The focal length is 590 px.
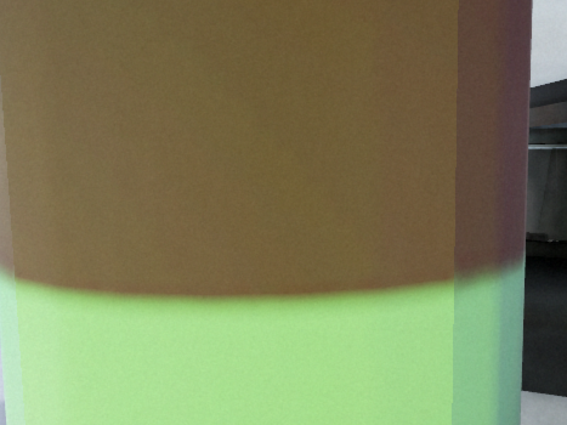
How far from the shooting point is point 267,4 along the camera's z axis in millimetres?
45

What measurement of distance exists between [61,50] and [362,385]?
3.8 cm

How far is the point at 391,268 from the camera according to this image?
0.161 feet

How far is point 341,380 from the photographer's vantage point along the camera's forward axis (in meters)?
0.049

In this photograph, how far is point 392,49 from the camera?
0.047 m

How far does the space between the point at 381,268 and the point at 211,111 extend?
1.9 centimetres

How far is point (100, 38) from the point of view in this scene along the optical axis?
0.154 feet

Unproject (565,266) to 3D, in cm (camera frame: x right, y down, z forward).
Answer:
(15.4, 3.0, 32.9)

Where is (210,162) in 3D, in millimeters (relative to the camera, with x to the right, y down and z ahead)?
(-6, -4, 46)

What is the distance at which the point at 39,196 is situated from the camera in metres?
0.052

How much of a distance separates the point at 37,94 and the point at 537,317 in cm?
31.7

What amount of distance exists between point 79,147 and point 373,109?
24 millimetres

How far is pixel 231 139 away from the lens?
4.6cm

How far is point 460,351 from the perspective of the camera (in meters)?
0.054

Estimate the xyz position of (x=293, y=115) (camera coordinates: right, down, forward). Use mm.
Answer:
(1, -7, 46)

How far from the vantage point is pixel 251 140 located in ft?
0.151
